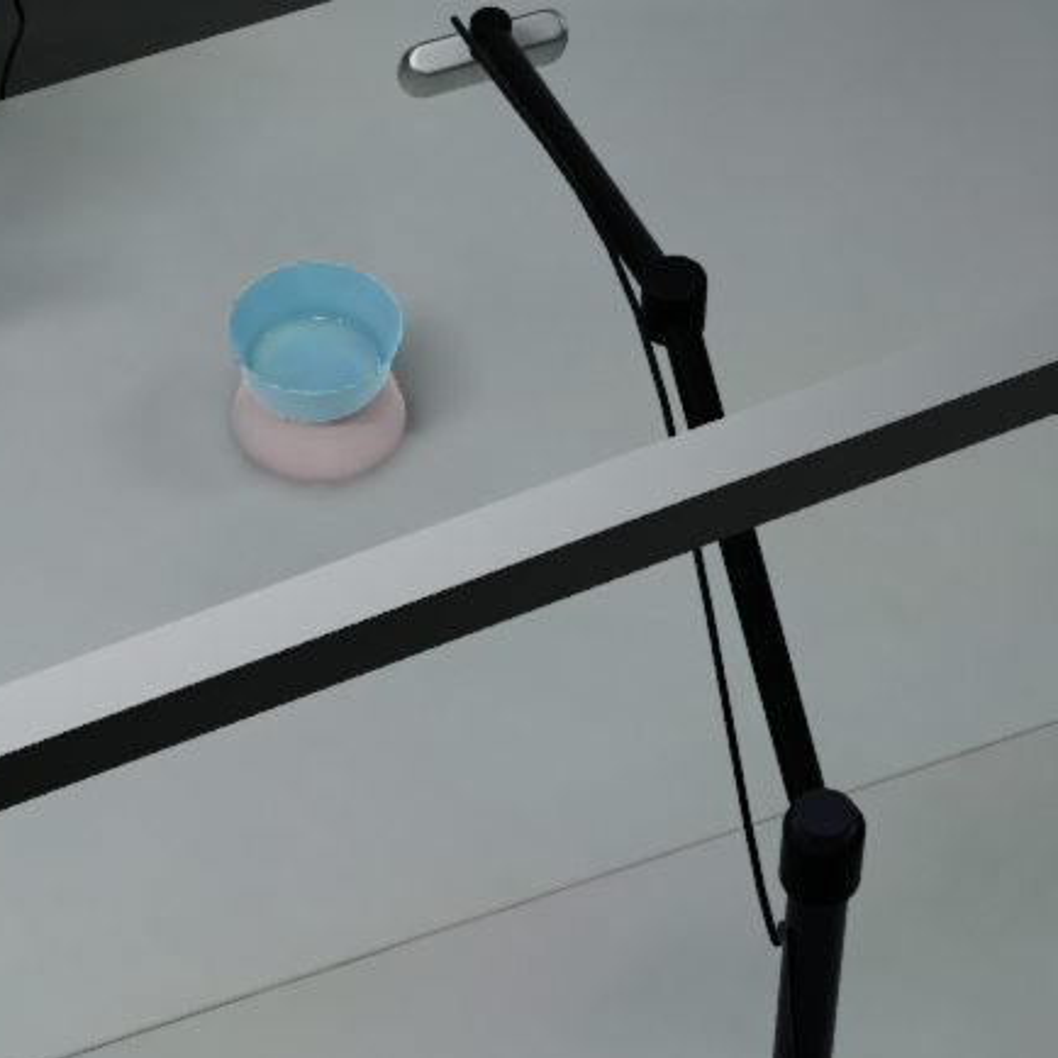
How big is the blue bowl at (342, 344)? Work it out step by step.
Real size ~ 11.5 cm
Edge pixels: (229, 341), (399, 341)
Size in the image = 399 - 229 = 170 px
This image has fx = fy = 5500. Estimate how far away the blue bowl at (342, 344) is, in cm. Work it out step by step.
Depth = focal length * real size / size in the image = 5500 * 11.5 / 170 = 372.1 cm
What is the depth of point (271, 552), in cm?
372.5
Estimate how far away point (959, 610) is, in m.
3.669
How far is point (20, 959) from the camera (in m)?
3.525
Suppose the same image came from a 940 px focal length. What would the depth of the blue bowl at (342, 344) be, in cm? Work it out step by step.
Depth = focal length * real size / size in the image = 940 * 11.5 / 170 = 63.6 cm
